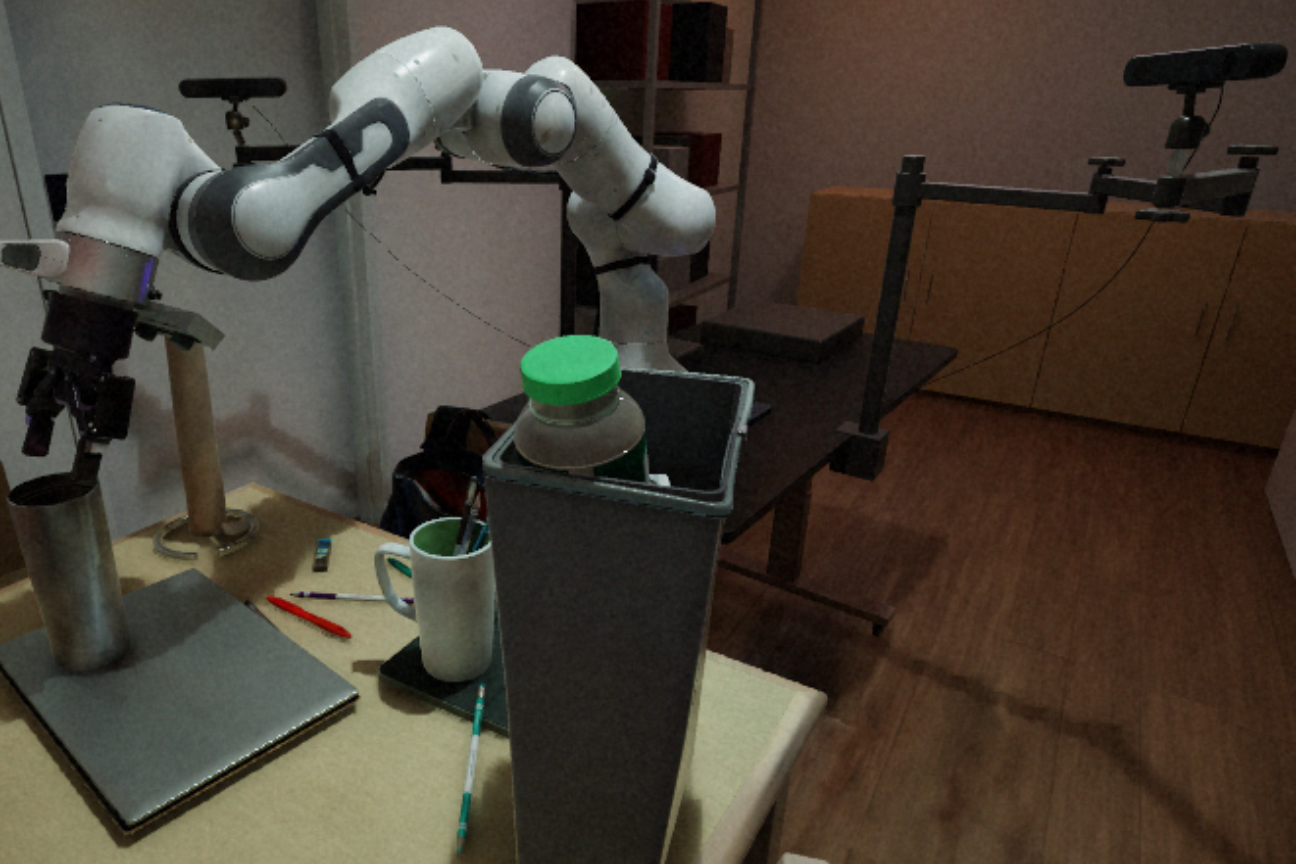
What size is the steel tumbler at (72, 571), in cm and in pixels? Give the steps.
Physical size ~ 20.3 cm
Edges: (48, 474), (97, 667)
Size in the image = sqrt((97 - 48)**2 + (667 - 474)**2) = 199 px
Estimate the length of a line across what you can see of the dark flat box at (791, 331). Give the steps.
Physical size ~ 35.4 cm
Edges: (705, 319), (852, 341)
Size in the image = sqrt((852 - 705)**2 + (341 - 319)**2) = 149 px
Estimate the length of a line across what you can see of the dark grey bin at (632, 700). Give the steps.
Physical size ~ 13.3 cm
Edges: (498, 618), (705, 653)
Size in the image = sqrt((705 - 498)**2 + (653 - 618)**2) = 210 px
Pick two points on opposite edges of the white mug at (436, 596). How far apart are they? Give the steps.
Physical size ~ 16.3 cm
Edges: (429, 521), (445, 681)
Size in the image = sqrt((445 - 429)**2 + (681 - 521)**2) = 161 px
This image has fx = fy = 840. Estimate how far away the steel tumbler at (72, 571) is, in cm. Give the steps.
Depth = focal length * physical size / size in the image = 840 * 20.3 / 199 = 85.7 cm
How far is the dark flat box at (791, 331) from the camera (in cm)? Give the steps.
Depth = focal length * physical size / size in the image = 840 * 35.4 / 149 = 199.6 cm
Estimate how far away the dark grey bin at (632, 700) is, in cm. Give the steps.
Depth = focal length * physical size / size in the image = 840 * 13.3 / 210 = 53.2 cm
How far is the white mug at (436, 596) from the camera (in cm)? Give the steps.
Depth = focal length * physical size / size in the image = 840 * 16.3 / 161 = 85.0 cm
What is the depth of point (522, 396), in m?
1.668
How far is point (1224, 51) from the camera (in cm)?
75.4
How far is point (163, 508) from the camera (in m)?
2.158
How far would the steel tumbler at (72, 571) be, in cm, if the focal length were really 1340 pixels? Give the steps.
Depth = focal length * physical size / size in the image = 1340 * 20.3 / 199 = 136.7 cm
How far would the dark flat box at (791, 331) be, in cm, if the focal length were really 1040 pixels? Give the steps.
Depth = focal length * physical size / size in the image = 1040 * 35.4 / 149 = 247.1 cm
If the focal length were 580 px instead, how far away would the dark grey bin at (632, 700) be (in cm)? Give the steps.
Depth = focal length * physical size / size in the image = 580 * 13.3 / 210 = 36.7 cm
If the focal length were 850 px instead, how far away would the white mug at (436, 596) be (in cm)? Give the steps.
Depth = focal length * physical size / size in the image = 850 * 16.3 / 161 = 86.1 cm
